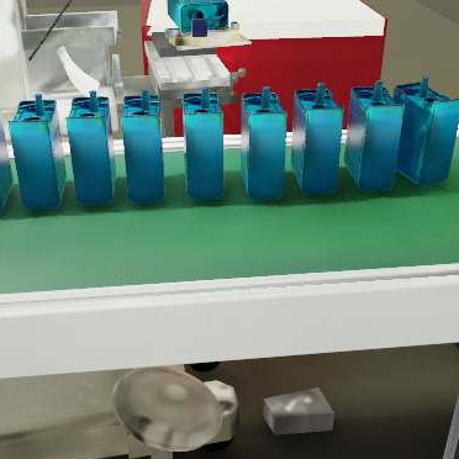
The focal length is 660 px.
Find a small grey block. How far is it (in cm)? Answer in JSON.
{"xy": [281, 416], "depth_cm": 156.9}
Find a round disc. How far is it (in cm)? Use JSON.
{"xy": [190, 418], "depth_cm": 120.3}
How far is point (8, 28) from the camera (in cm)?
98.4
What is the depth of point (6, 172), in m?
0.870
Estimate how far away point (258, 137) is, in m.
0.821
